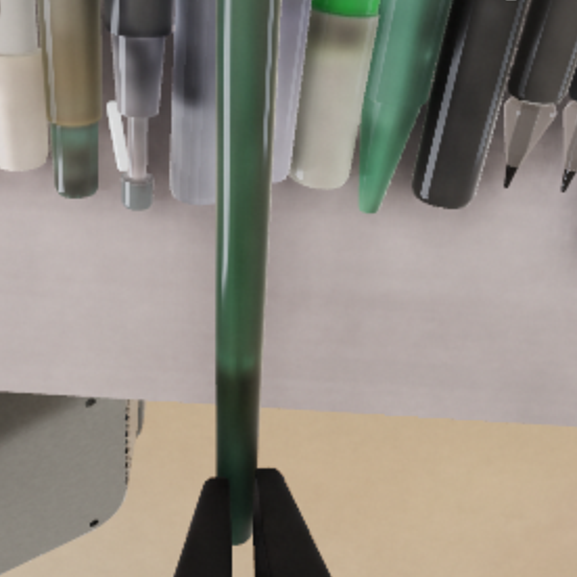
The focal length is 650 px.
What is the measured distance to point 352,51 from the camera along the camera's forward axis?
9.2 cm

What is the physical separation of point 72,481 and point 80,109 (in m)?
0.654

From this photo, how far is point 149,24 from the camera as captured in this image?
0.086 meters

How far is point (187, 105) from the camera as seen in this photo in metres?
0.090

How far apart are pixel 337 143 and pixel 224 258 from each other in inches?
1.44

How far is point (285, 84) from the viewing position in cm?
9.2

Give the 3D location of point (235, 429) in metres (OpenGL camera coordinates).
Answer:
(-0.007, -0.018, -0.088)

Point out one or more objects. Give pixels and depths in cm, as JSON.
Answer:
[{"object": "black pen", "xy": [477, 30], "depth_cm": 9.1}]

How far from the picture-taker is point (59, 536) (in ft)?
2.338

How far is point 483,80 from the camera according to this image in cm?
9.4

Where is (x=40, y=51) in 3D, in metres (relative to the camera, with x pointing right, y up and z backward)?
(-0.038, 0.036, -0.092)

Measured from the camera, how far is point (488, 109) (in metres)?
0.097

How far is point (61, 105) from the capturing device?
0.310 ft

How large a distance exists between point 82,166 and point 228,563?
62mm

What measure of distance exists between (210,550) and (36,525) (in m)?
0.686
